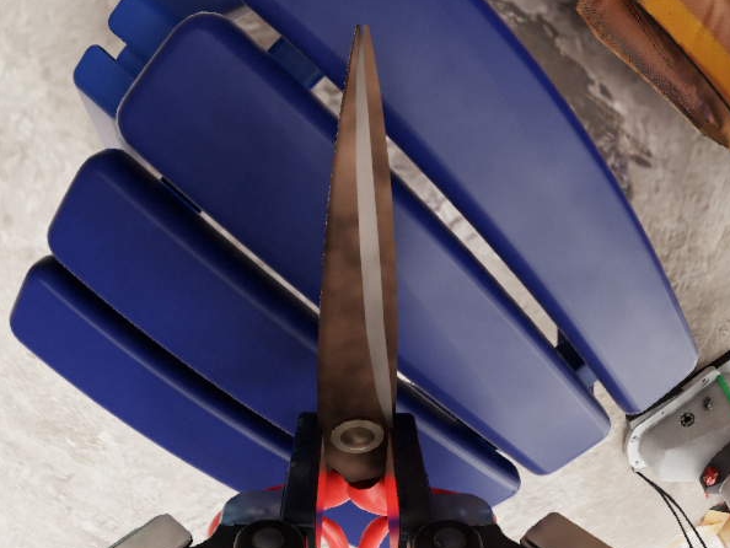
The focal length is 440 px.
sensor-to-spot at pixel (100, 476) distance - 56 cm
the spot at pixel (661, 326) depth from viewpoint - 14 cm
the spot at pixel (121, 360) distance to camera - 14 cm
